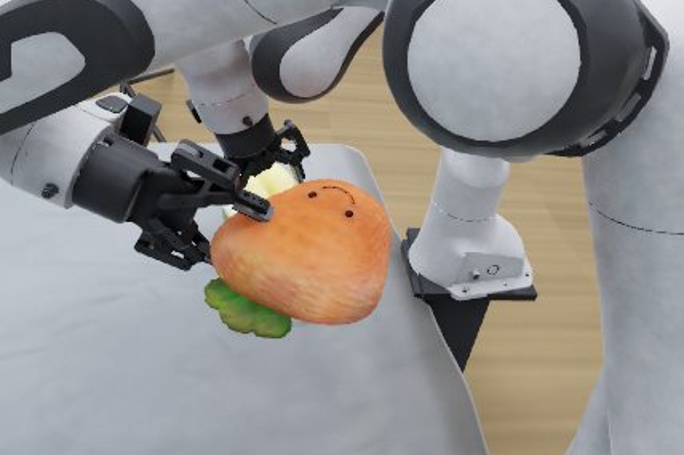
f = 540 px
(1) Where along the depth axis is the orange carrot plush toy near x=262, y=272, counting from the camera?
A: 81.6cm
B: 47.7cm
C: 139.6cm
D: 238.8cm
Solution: B
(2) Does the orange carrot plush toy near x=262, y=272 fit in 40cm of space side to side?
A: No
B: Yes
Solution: B
